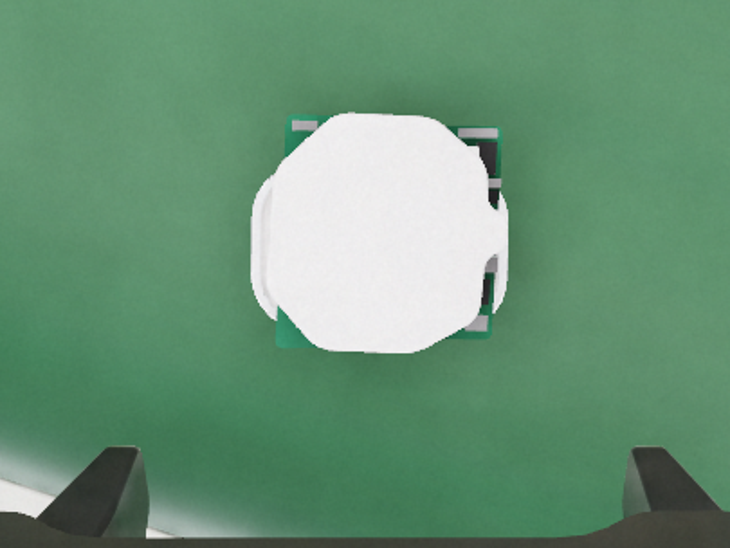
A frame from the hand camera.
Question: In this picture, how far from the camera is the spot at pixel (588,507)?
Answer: 24.7 cm

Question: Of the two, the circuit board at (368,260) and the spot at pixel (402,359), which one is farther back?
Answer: the spot at pixel (402,359)

